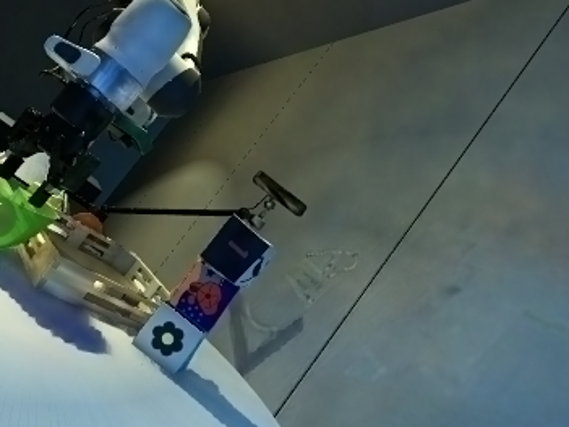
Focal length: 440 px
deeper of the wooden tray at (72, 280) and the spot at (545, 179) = The spot at (545, 179).
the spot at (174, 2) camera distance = 24.4 inches.
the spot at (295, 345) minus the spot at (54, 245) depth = 27.7 inches.
